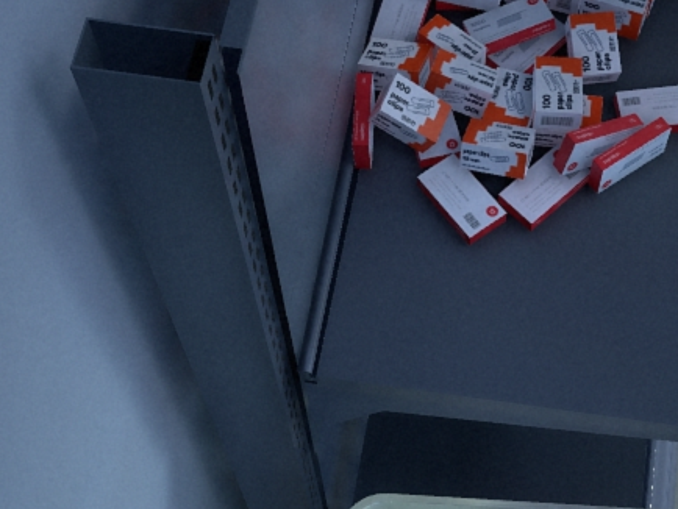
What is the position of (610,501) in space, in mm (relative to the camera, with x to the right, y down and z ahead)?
(278, 254, 1411)

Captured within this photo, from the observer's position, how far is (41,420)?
79.7 centimetres

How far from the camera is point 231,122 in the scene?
745 millimetres

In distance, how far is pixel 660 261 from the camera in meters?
1.06

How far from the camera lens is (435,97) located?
42.64 inches

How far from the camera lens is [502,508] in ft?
3.99

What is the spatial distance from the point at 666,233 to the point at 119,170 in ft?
1.58

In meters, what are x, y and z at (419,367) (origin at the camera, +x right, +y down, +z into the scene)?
(0.060, 0.084, 1.027)

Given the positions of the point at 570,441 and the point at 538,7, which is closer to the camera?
the point at 538,7

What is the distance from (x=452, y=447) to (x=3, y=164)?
847mm

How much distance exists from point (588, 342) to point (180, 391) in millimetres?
336

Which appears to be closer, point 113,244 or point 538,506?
point 113,244

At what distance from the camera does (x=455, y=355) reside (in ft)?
3.38

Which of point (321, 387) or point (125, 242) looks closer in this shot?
point (125, 242)

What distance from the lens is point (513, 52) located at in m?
1.13

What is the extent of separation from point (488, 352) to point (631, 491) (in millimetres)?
462

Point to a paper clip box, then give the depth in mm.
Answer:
(428, 113), 1077 mm

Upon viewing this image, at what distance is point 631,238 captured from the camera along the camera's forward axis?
1.07 meters
